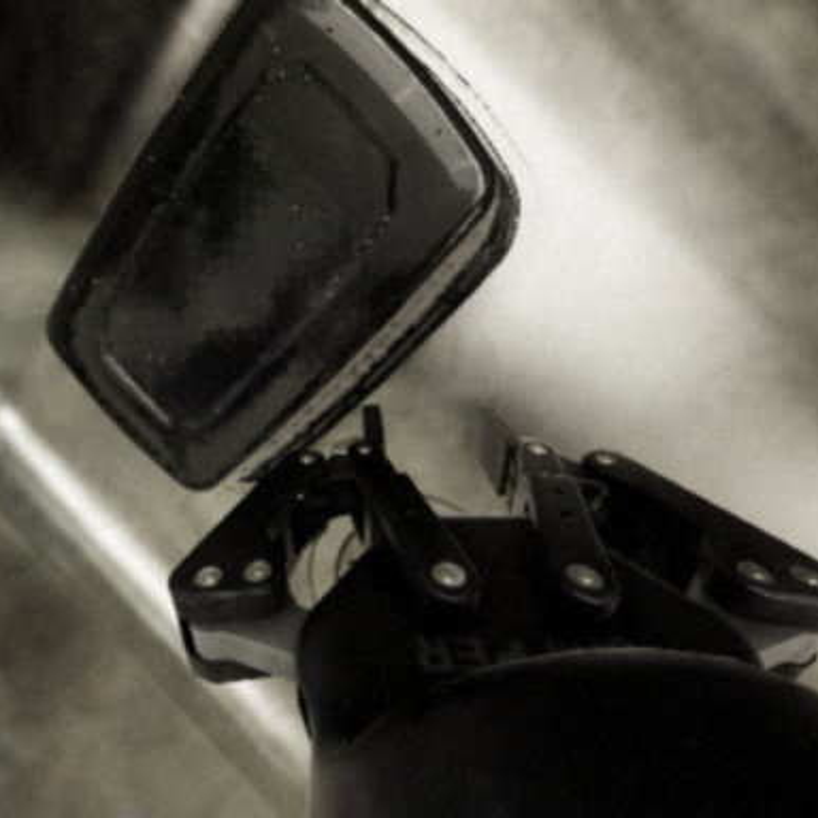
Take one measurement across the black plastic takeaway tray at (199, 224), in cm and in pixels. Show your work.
Real size ≈ 18.1 cm
Edge pixels: (98, 404), (432, 70)
Size in the image = √((432 - 98)² + (404 - 70)²) = 472 px
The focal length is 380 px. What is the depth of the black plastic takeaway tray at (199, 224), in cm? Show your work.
Depth = focal length × real size / size in the image = 380 × 18.1 / 472 = 14.6 cm
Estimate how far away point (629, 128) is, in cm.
14.7
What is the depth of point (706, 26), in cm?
13.2
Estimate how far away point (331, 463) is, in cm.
12.8
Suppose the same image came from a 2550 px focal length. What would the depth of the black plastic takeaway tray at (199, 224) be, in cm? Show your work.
Depth = focal length × real size / size in the image = 2550 × 18.1 / 472 = 97.8 cm
